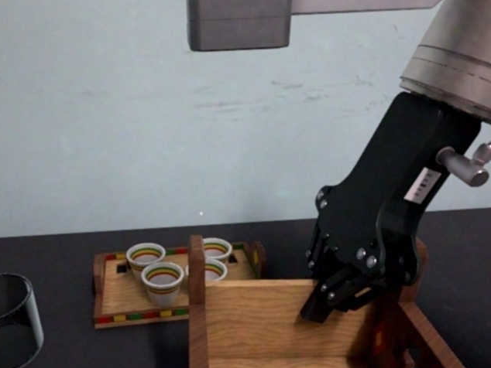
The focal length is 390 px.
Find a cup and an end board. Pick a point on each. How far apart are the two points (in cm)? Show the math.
Cup: pixel (164, 279), depth ≈ 38.5 cm
End board: pixel (198, 328), depth ≈ 21.6 cm
Offset across the image ≈ 3.2 cm
Depth offset = 38.5 − 21.6 = 16.9 cm
Total distance = √(offset across the image² + depth offset²) = √(3.2² + 16.9²) = 17.2 cm
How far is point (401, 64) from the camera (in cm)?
48.6
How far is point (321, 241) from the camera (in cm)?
25.9
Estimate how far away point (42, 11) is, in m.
0.411
